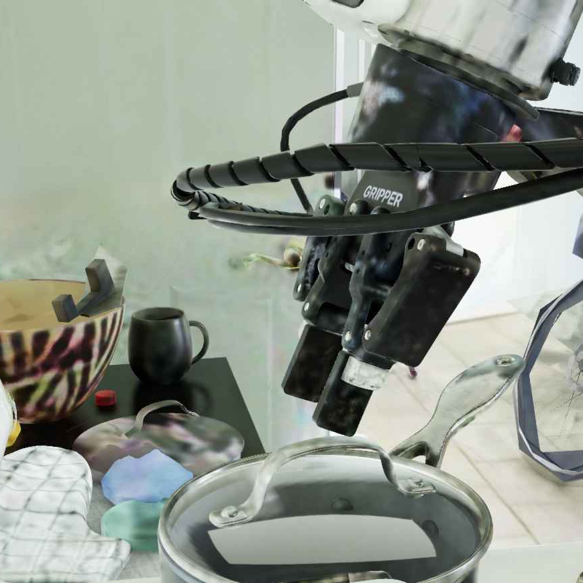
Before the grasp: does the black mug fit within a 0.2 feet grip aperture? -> No
